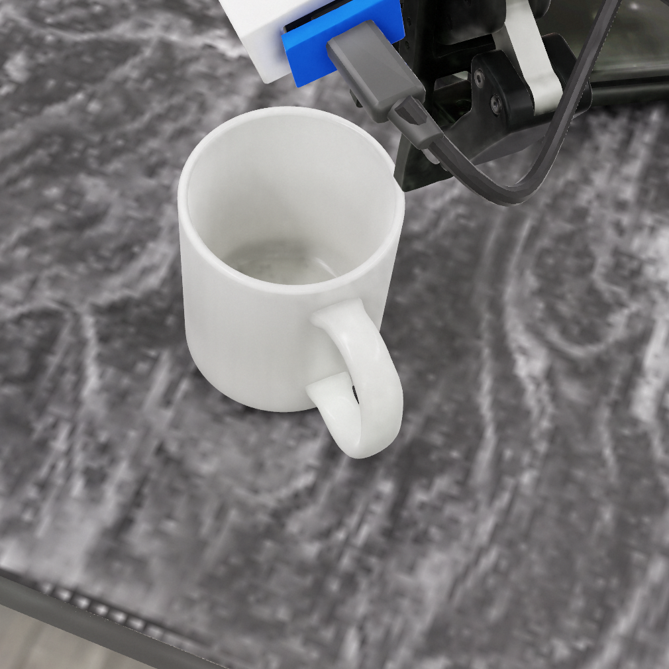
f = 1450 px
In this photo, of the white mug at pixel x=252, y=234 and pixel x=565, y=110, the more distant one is the white mug at pixel x=252, y=234.
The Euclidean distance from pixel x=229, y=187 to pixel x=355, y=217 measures 2 inches.
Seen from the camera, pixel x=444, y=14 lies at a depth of 16 inches.
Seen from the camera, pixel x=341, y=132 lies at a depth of 21 inches.
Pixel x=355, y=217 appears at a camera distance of 23 inches.
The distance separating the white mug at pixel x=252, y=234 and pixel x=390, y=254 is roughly 4 inches.
